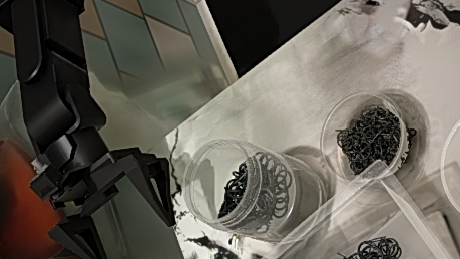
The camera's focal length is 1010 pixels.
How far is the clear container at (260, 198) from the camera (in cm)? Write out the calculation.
Physical size ≈ 11.5 cm
Opposite edges: (185, 169), (292, 205)
Size in the image = sqrt((292 - 185)^2 + (205 - 169)^2) = 113 px
Distance = focal length * physical size / size in the image = 1010 * 11.5 / 113 = 102.8 cm
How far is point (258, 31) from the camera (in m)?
1.803
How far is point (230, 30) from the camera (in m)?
1.843
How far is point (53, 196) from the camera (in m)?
1.051
